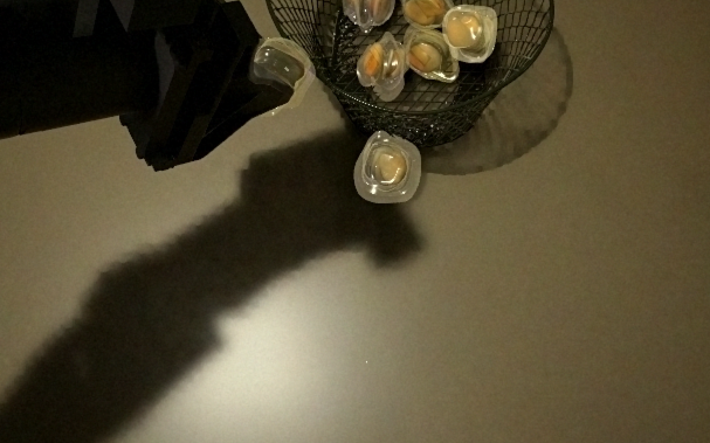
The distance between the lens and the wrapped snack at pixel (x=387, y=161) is 526 millimetres.
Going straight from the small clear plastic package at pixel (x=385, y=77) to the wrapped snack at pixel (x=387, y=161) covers 73 millimetres.
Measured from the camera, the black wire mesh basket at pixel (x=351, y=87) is 576 millimetres away.
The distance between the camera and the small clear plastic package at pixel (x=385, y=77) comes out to 555 millimetres.
